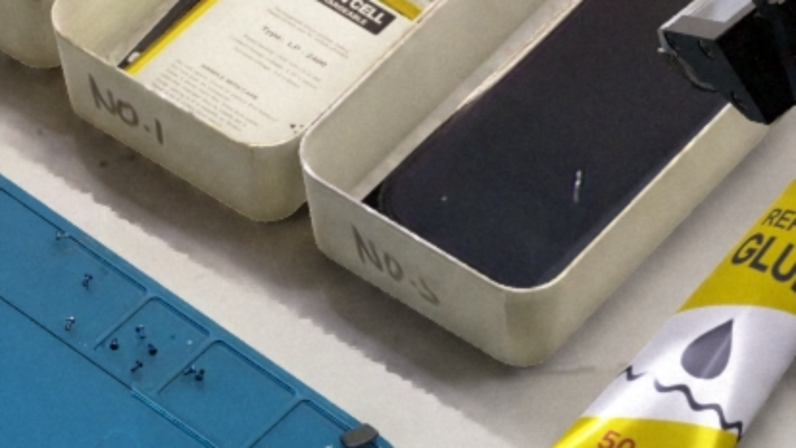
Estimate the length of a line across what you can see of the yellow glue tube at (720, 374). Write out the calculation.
True size ≈ 3.7 cm
Opposite edges: (665, 324), (759, 409)
Size in the image = √((759 - 665)² + (409 - 324)²) = 127 px
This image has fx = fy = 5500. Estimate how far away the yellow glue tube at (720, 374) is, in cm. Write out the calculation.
Depth = focal length × true size / size in the image = 5500 × 3.7 / 127 = 160.2 cm
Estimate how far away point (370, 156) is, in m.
1.57
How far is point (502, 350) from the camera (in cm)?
152.5
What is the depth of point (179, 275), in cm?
156.2
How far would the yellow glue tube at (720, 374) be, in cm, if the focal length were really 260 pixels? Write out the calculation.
Depth = focal length × true size / size in the image = 260 × 3.7 / 127 = 7.6 cm
